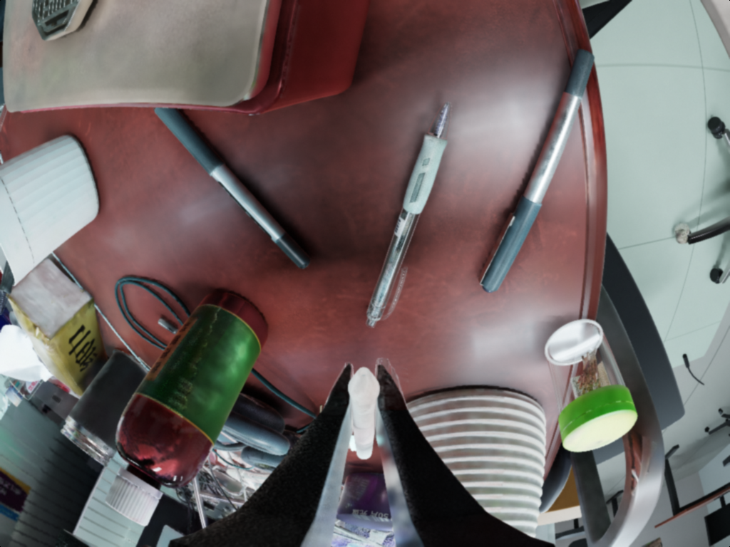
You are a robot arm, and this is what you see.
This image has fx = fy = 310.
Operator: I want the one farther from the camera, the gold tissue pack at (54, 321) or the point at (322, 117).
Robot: The gold tissue pack at (54, 321).
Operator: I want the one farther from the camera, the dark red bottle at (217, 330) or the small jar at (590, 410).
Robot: The dark red bottle.
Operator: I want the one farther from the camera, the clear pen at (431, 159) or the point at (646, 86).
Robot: The point at (646, 86).
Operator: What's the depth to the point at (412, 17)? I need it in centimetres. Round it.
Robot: 10 centimetres.
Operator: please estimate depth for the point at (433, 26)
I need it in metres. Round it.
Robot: 0.10 metres.
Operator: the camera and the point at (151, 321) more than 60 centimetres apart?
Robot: No.
